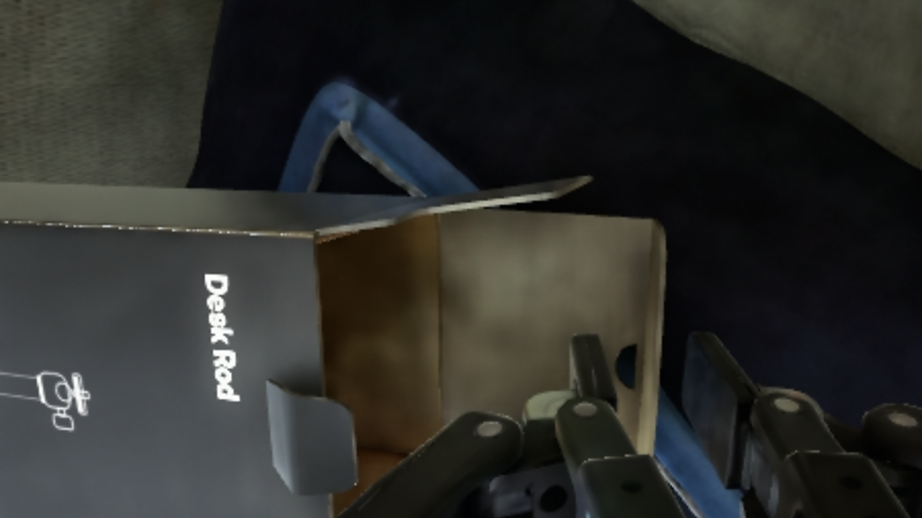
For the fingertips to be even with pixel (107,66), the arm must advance 18.2 cm.
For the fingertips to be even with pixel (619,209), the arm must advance 5.4 cm.
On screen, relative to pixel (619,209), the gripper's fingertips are lower.
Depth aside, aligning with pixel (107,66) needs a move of 22.5 cm to the left and 7.5 cm up.
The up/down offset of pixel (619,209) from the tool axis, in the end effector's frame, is 3.1 cm up.
